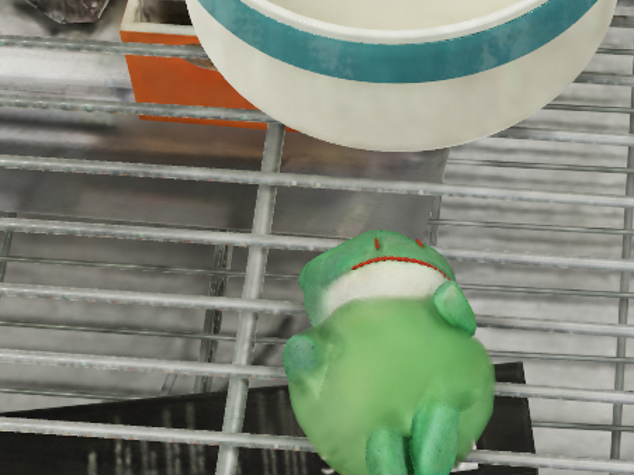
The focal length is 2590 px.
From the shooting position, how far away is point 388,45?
2.111ft

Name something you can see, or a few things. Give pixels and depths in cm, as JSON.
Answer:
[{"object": "small green toy", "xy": [422, 416], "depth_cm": 61.7}]

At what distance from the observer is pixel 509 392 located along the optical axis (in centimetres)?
65.3

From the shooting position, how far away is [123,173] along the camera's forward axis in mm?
696

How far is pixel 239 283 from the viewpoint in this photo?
1.54 metres

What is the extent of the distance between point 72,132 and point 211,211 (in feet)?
0.34

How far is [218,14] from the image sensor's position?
66.5 cm

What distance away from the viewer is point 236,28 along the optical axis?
0.66 meters

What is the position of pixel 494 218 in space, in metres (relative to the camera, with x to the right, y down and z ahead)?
(0.106, -0.011, 1.554)

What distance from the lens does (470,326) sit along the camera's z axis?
2.071ft

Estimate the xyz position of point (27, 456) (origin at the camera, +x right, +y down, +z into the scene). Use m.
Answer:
(-0.131, 0.099, 1.182)

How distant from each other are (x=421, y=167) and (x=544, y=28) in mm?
631

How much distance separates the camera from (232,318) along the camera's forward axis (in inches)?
60.04
